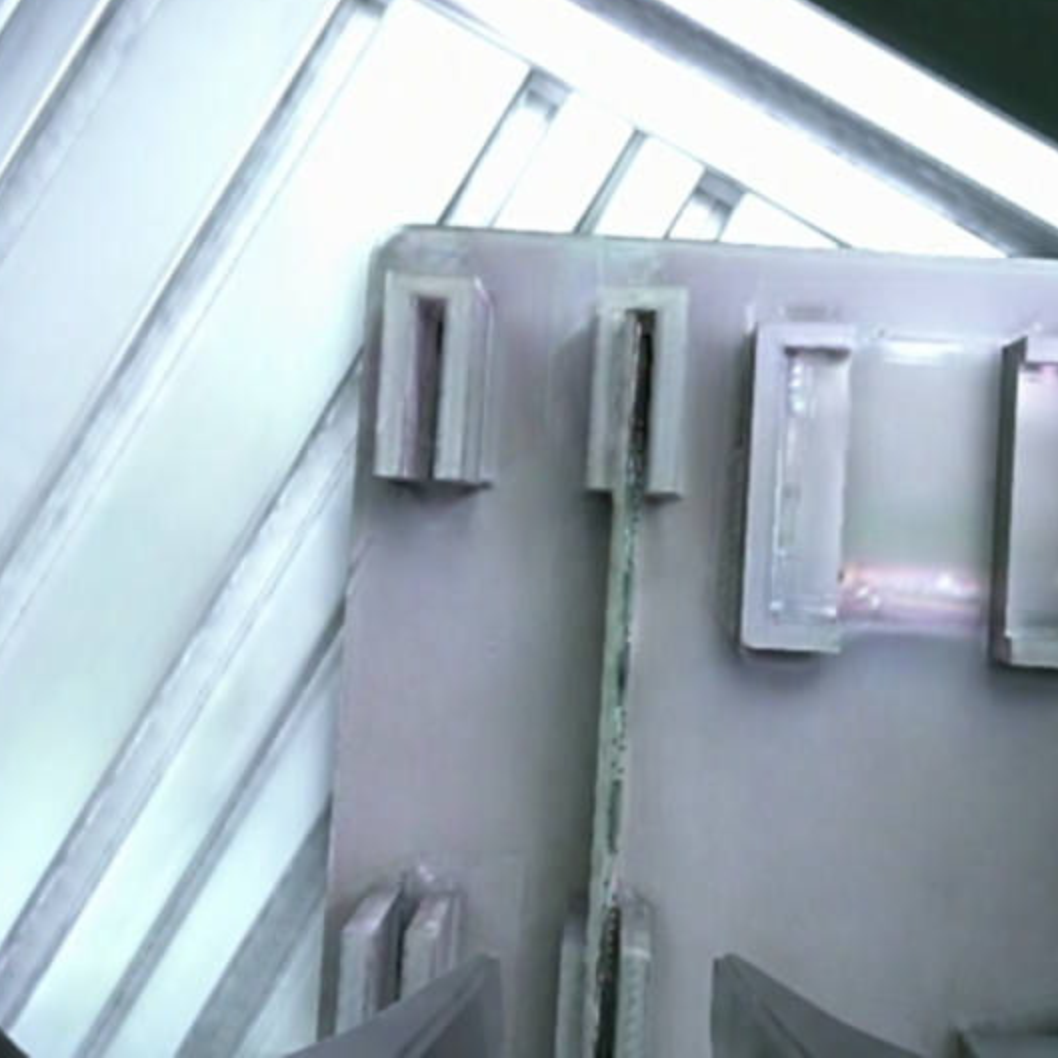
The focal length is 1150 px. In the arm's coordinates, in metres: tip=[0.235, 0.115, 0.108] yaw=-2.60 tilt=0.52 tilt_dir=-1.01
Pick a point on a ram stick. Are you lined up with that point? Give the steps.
Ram stick: pixel (601, 915)
Where the gripper would land: (614, 819)
Error right in the picture ≈ -0.003 m
Error up in the picture ≈ -0.015 m
Picture right, in the arm's axes = (cos(yaw), sin(yaw)) = (cos(-2.60), sin(-2.60)) = (-0.857, -0.516)
Picture up, in the arm's axes = (-sin(yaw), cos(yaw)) = (0.516, -0.857)
Move = error right × picture right + error up × picture up = -0.003 × (-0.857, -0.516) + (-0.015) × (0.516, -0.857) = (-0.005, 0.014) m
Target = tip + move = (0.235, 0.115) + (-0.005, 0.014) = (0.230, 0.129) m
Distance to move = √((-0.005)² + 0.014²) = 0.015 m
Lined up (within 0.02 m)? 0.015 < 0.02, so yes
